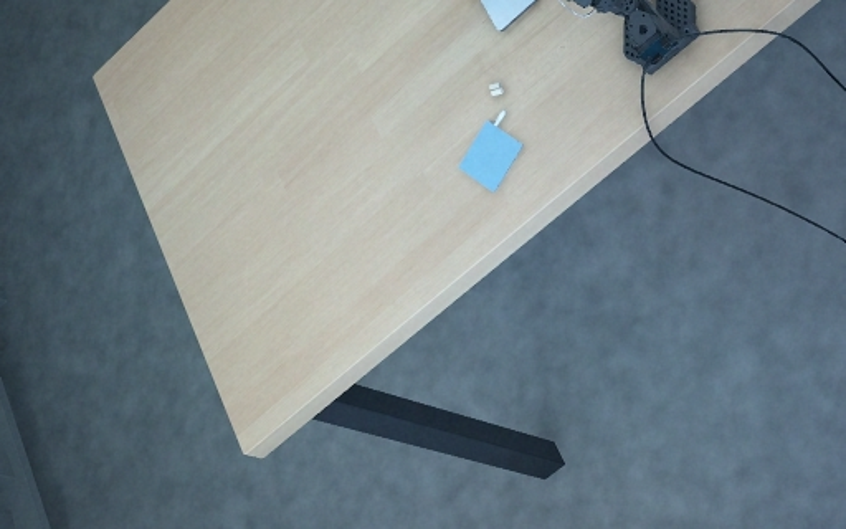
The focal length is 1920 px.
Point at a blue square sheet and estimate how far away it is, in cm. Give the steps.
Position in the image: (493, 156)
Edge pixels: (476, 180), (505, 132)
Size in the image = √((505 − 476)² + (180 − 132)²) = 56 px
True size ≈ 7.6 cm
Depth = focal length × true size / size in the image = 1920 × 7.6 / 56 = 260.6 cm
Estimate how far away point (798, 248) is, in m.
3.145
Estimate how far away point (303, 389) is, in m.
2.718
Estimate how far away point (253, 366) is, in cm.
278.5
